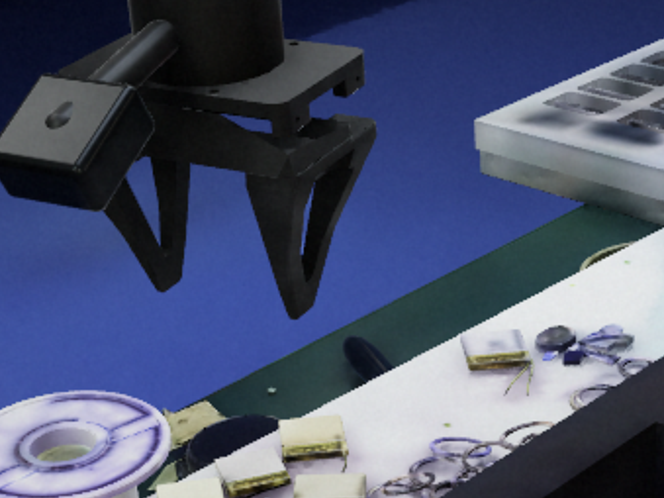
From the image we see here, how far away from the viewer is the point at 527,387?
642 mm

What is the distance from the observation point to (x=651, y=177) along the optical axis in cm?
93.4

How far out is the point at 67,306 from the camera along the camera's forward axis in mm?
2595

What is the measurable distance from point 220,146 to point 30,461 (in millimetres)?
173

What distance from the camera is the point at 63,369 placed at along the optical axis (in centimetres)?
241.6

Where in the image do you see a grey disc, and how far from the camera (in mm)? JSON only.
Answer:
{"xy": [567, 344], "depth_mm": 668}

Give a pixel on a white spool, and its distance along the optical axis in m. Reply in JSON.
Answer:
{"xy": [42, 448], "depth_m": 0.519}

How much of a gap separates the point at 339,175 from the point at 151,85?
0.084m

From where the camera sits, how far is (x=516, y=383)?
0.650m

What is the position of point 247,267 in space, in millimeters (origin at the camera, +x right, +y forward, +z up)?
(-130, 2683, -29)

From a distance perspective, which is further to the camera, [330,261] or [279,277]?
[330,261]

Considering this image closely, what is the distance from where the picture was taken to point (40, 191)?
58.8 centimetres

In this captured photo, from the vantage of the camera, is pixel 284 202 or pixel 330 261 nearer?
pixel 284 202

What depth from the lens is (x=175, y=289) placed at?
8.623 ft

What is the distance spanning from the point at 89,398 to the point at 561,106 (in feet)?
1.799

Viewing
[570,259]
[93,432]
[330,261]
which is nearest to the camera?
[93,432]

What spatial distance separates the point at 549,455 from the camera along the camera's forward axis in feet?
1.696

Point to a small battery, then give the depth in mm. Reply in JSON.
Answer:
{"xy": [314, 434], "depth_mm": 616}

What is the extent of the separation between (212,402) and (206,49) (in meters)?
0.224

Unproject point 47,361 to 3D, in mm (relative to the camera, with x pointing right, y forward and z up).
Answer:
(-397, 2440, -157)
